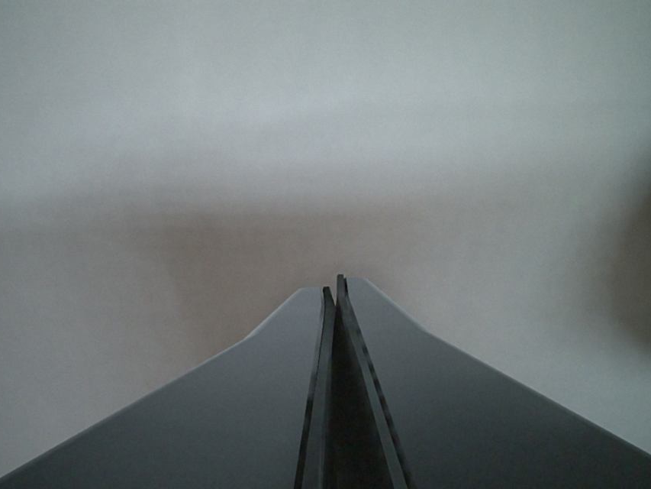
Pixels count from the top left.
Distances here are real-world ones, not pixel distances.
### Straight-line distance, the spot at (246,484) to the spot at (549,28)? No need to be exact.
Around 8cm, point to point.

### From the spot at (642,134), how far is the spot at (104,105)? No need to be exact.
Roughly 7cm.

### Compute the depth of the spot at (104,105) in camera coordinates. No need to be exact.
The spot at (104,105) sits about 11cm away.

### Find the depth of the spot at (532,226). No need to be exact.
Close to 13cm.

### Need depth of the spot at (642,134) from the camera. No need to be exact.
The camera is 12cm from the spot at (642,134).

